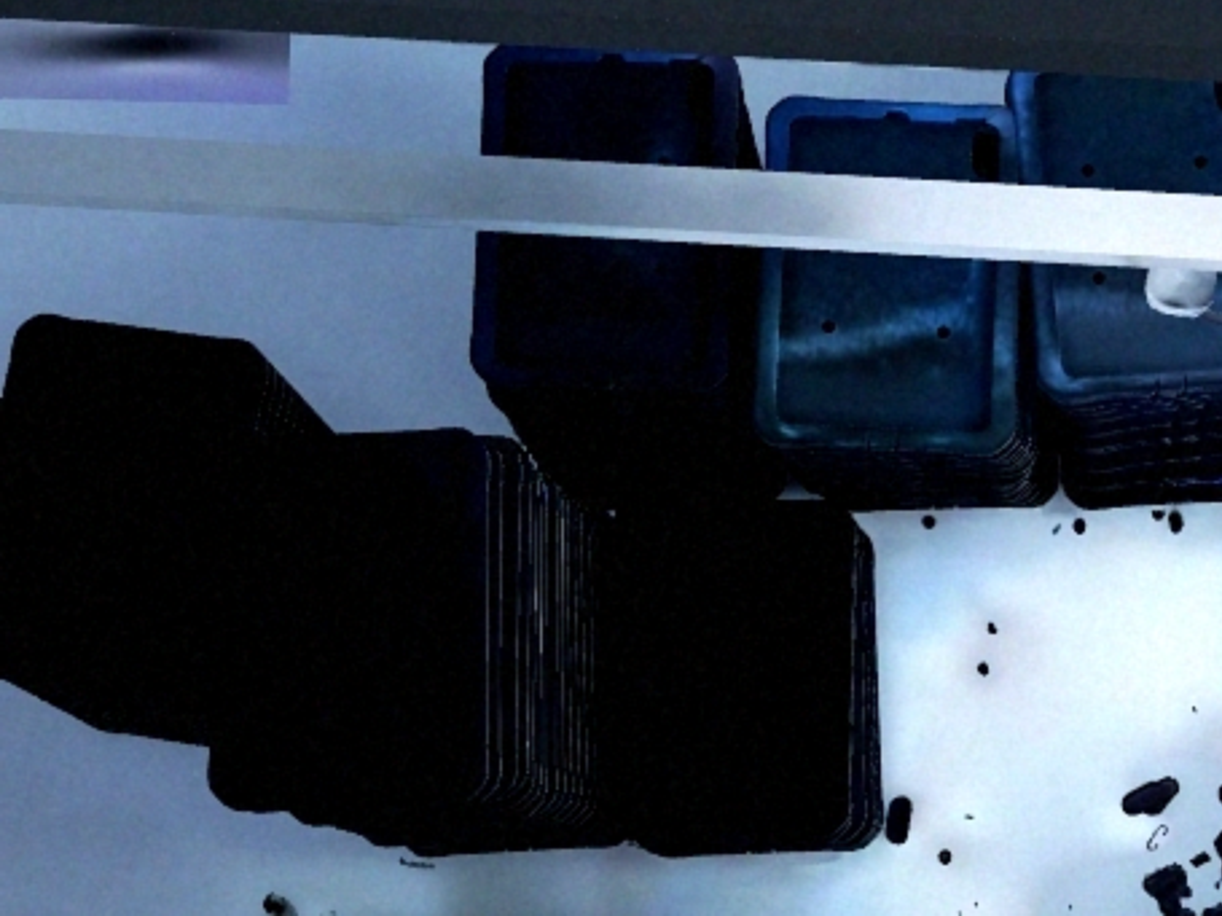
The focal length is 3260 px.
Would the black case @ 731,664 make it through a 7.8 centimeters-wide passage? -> No
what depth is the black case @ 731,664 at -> 195 centimeters
